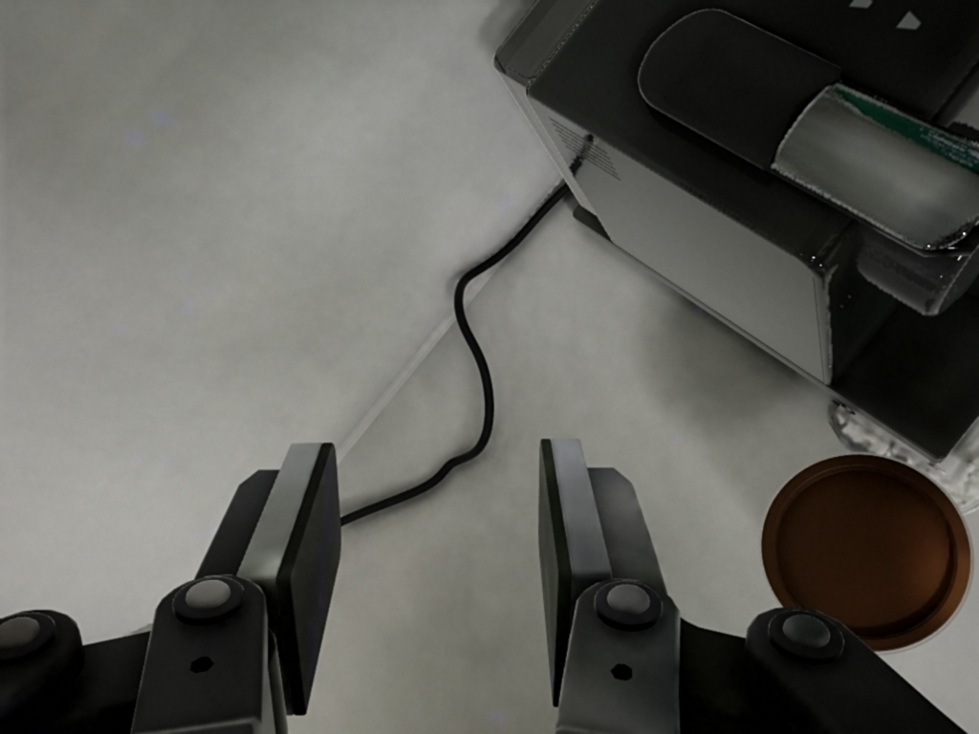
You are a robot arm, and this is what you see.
Operator: How much lateral travel brings the tool tip in line with the point at (100, 239) (mm)?
Robot: Left by 186 mm.
Operator: Where does the point at (157, 111) sit laterally compared with the fingertips (mm)?
Robot: Left by 151 mm.
Operator: Tell me how far the end effector's fingertips are from the point at (747, 60). Report lengths in mm.
Robot: About 349 mm.
Operator: what's the forward distance to the point at (100, 239) from the fingertips along the gripper's axis
Report lengths in mm.
Robot: About 316 mm.
Operator: What is the forward (approach-axis) distance from the jaw tips to the point at (157, 111) (mm)?
Robot: About 320 mm.
